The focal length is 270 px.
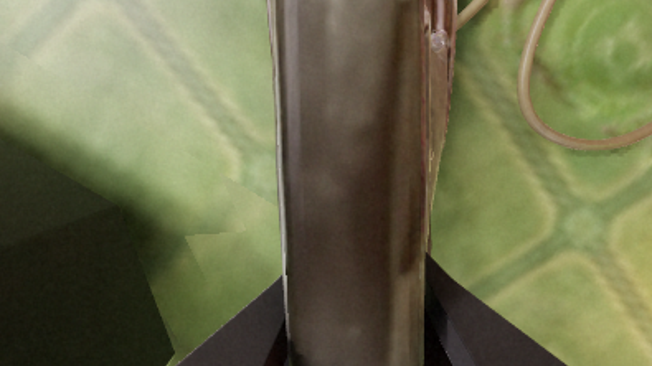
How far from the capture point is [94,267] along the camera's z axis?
0.131m

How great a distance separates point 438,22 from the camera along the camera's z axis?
0.437 ft

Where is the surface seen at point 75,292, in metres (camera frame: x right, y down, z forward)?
(-0.099, 0.043, 0.122)

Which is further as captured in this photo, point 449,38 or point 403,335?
point 449,38

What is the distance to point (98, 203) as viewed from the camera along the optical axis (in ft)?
0.464

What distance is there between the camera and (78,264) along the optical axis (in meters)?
0.124

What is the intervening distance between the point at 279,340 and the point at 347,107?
48 mm

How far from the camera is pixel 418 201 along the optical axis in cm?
4.8

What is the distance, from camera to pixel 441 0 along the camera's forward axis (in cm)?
13.0

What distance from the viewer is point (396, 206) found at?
47mm

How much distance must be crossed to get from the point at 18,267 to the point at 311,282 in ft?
0.382

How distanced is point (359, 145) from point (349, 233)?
0.016 m

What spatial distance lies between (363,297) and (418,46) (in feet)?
0.151

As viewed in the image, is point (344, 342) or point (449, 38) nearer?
point (344, 342)

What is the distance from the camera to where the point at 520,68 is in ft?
0.462

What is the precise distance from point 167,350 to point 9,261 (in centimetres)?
8.7

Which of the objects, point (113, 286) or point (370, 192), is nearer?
point (370, 192)

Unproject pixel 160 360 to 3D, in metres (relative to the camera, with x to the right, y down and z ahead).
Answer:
(-0.083, 0.091, 0.155)

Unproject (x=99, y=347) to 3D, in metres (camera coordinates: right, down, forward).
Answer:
(-0.093, 0.068, 0.127)

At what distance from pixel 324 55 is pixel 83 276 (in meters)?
0.142

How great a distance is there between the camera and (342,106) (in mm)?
45
